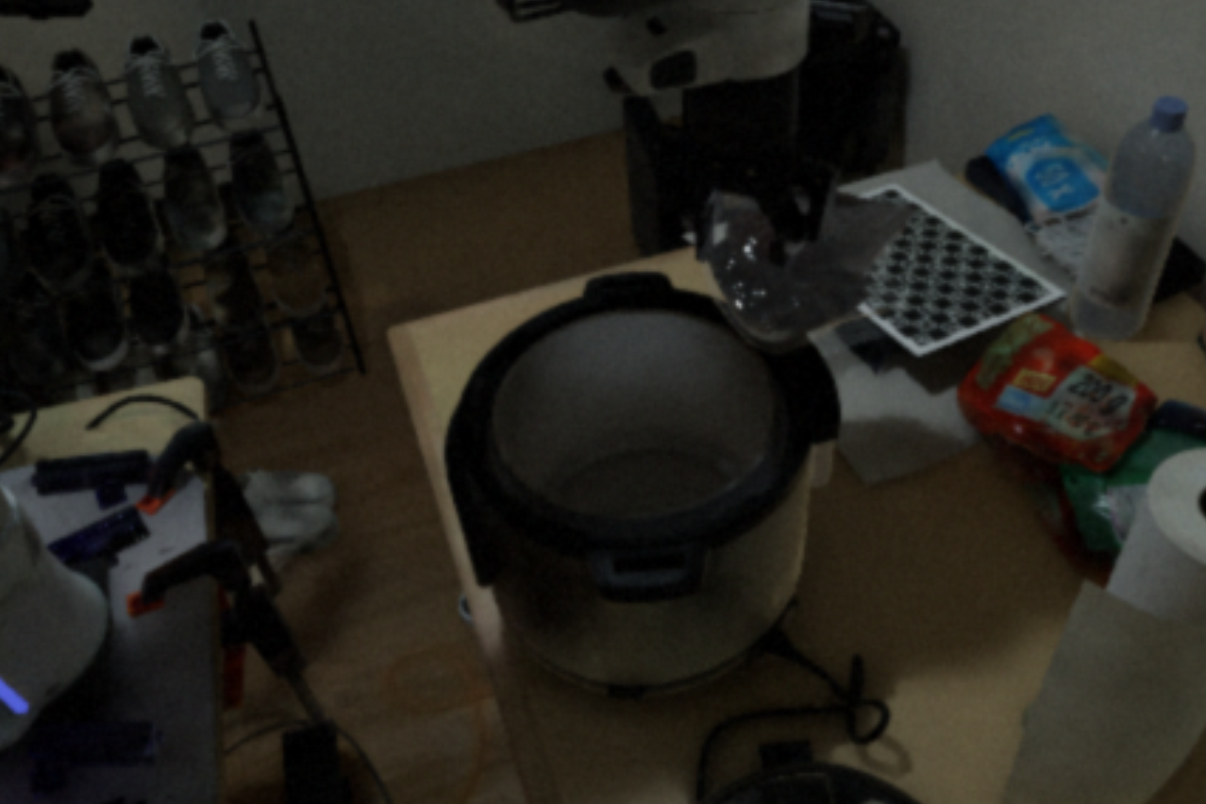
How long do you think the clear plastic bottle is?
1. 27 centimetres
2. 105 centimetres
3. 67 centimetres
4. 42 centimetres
1
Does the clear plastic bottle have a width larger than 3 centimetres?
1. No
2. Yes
2
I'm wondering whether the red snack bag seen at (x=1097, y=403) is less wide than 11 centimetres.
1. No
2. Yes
1
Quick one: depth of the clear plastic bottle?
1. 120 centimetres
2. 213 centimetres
1
